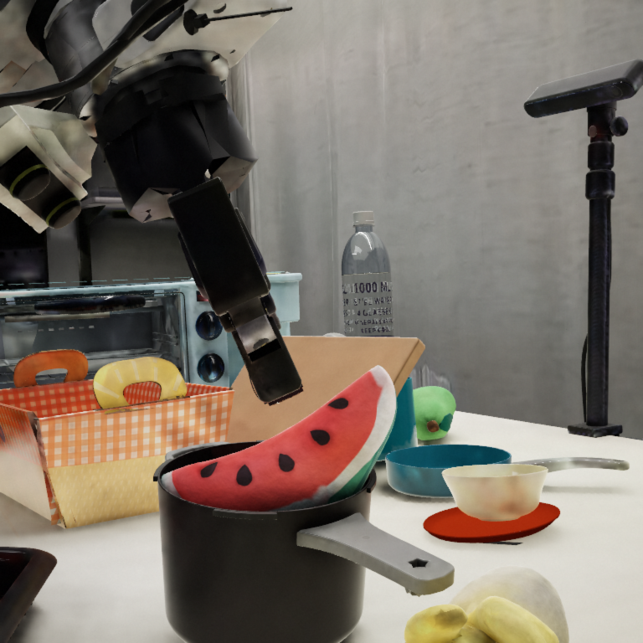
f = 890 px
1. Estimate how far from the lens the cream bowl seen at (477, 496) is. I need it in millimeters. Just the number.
645
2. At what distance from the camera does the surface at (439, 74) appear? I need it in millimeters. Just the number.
1907
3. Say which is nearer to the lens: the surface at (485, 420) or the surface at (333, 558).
surface at (333, 558)
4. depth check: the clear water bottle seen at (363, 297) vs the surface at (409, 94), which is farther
surface at (409, 94)
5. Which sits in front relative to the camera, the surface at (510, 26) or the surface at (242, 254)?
surface at (242, 254)
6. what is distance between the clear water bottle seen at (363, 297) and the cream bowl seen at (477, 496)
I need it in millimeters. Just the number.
659
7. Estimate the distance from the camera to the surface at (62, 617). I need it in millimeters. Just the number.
523
